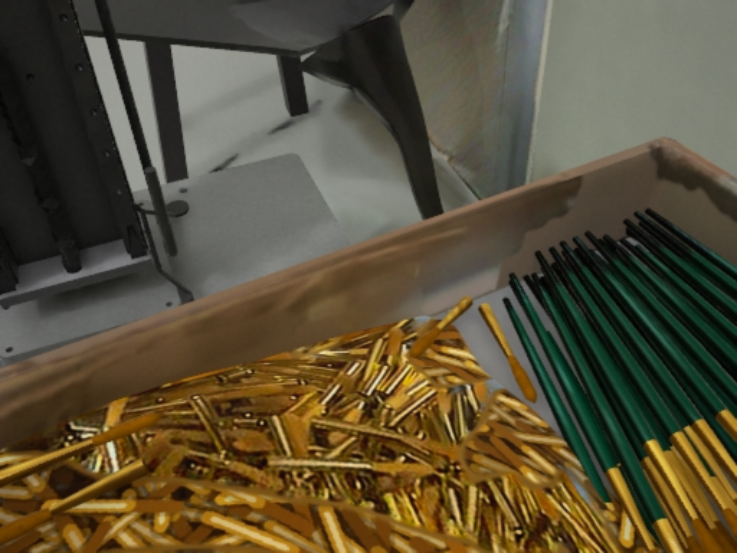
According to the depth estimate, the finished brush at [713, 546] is 29.3 cm from the camera.
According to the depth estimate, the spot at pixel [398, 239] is 37.4 cm from the camera.
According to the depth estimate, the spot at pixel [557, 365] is 37.0 cm from the camera.
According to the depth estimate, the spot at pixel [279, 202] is 88.5 cm from the camera.
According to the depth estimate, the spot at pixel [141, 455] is 30.6 cm from the camera.
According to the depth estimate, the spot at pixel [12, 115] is 61.3 cm from the camera.
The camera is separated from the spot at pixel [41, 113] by 65.3 cm.
